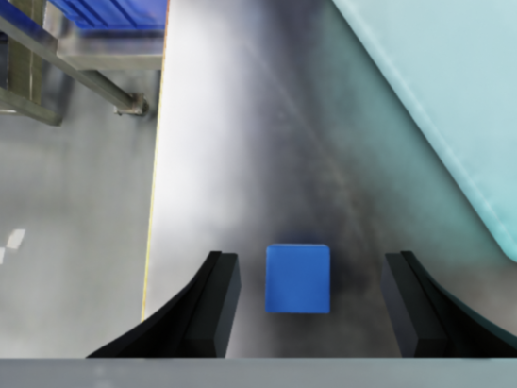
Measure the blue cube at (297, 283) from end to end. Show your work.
True size ≈ 3.5 cm
Edges: (297, 243), (297, 312)
Apparent size = 312 - 243 = 69 px
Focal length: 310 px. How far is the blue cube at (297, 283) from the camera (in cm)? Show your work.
Distance from the camera = focal length * true size / apparent size = 310 * 3.5 / 69 = 15.7 cm
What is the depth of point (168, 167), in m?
0.206
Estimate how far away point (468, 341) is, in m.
0.099
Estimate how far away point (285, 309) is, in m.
0.158
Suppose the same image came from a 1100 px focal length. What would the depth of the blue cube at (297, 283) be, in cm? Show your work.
Distance from the camera = focal length * true size / apparent size = 1100 * 3.5 / 69 = 55.8 cm
